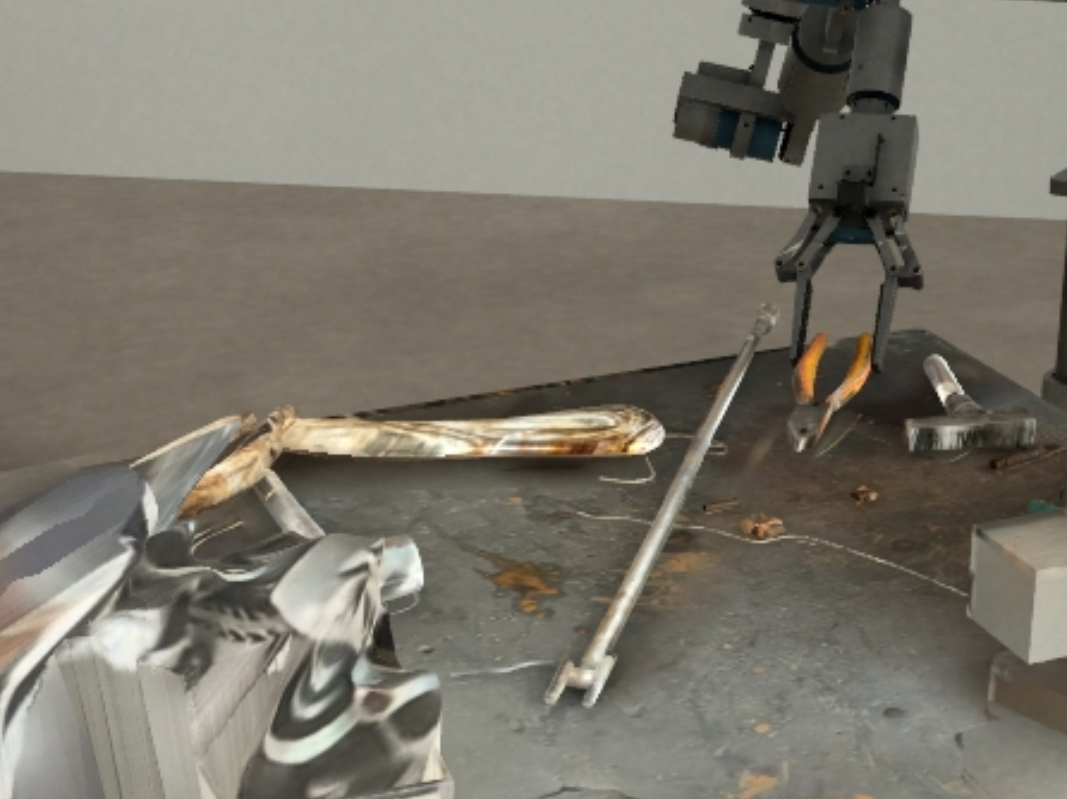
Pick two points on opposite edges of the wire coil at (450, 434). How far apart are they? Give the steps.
Real size ~ 30.6 cm
Endpoints: (282, 438), (662, 430)
Apparent size = sqrt((662 - 282)**2 + (438 - 430)**2) = 380 px
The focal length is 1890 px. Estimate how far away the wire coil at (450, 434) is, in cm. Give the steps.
Depth = focal length * real size / apparent size = 1890 * 30.6 / 380 = 152.2 cm
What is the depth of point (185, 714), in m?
1.063
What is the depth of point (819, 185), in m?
1.611
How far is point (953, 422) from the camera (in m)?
1.530
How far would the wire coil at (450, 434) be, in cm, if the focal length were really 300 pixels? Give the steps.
Depth = focal length * real size / apparent size = 300 * 30.6 / 380 = 24.2 cm
